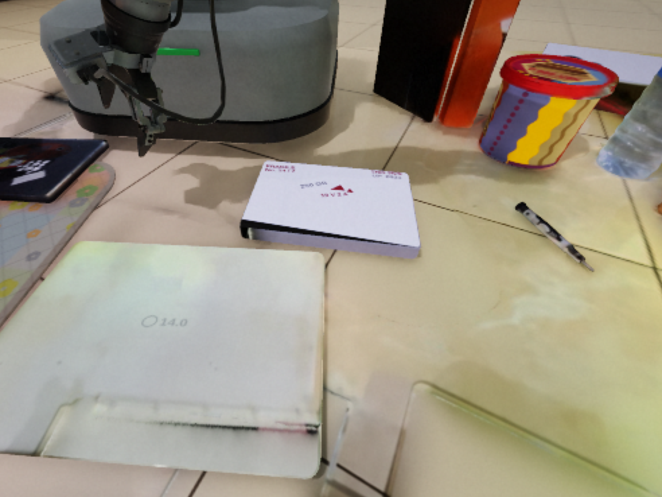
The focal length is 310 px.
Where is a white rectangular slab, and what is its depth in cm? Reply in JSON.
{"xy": [296, 210], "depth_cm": 49.6}
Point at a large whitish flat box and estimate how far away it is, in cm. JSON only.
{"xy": [143, 317], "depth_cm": 36.6}
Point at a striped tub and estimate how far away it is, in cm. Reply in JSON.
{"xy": [545, 116], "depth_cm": 54.7}
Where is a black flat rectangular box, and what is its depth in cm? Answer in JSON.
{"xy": [51, 163], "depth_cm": 61.2}
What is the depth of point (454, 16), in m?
0.62
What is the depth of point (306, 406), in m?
0.30
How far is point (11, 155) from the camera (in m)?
0.64
